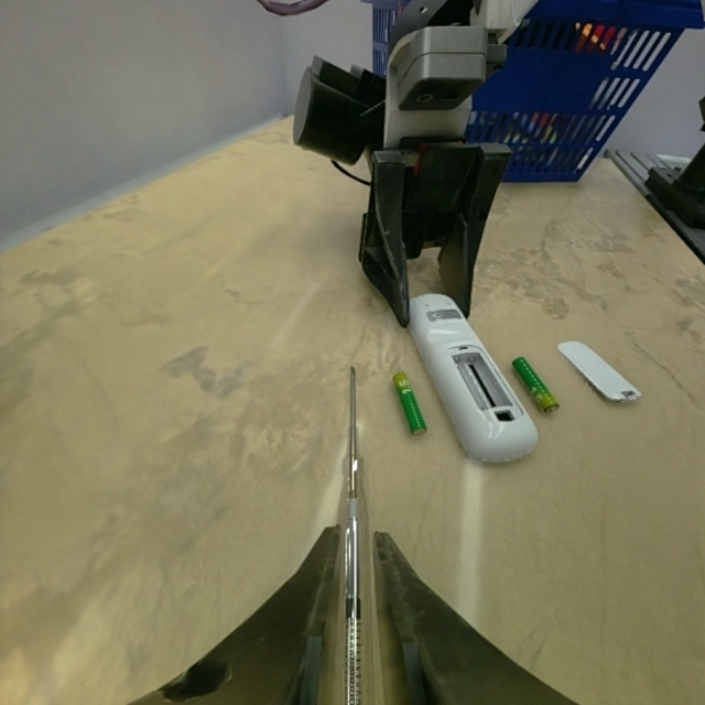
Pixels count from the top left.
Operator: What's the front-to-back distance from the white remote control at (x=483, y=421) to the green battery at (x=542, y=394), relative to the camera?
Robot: 29 millimetres behind.
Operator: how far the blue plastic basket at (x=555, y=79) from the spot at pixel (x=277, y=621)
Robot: Just about 604 millimetres.
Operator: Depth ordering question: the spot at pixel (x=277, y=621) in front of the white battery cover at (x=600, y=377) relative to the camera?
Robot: Yes.
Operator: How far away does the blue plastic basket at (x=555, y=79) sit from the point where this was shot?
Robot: 409 millimetres.
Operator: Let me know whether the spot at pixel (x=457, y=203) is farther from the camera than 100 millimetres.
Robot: Yes.
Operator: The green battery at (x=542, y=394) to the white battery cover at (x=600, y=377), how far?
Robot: I get 59 millimetres.
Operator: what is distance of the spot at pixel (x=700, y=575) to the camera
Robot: The camera is 153 millimetres from the spot at pixel (x=700, y=575).
